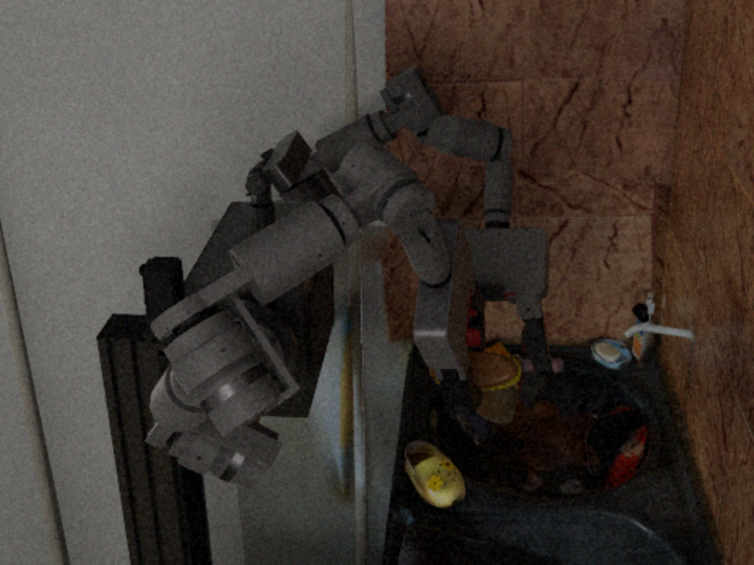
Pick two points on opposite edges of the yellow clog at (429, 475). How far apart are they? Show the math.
True span ≈ 8.2 cm
Endpoints: (414, 486), (451, 461)
Span in the image = √((451 − 414)² + (486 − 461)²) = 45 px
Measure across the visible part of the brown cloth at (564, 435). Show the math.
True span ≈ 28.1 cm
Endpoints: (498, 426), (626, 445)
Span in the image = √((626 − 498)² + (445 − 426)²) = 129 px
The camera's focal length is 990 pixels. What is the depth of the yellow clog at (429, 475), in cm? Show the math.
Distance from the camera = focal length × true span / span in the image = 990 × 8.2 / 45 = 180.4 cm
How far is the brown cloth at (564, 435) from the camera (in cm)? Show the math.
Distance from the camera = focal length × true span / span in the image = 990 × 28.1 / 129 = 215.7 cm
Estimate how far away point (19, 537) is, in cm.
267.1
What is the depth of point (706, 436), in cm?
181.7
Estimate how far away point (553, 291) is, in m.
2.298
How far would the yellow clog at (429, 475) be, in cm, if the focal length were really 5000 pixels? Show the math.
Distance from the camera = focal length × true span / span in the image = 5000 × 8.2 / 45 = 911.1 cm
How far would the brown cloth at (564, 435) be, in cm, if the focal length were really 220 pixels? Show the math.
Distance from the camera = focal length × true span / span in the image = 220 × 28.1 / 129 = 47.9 cm
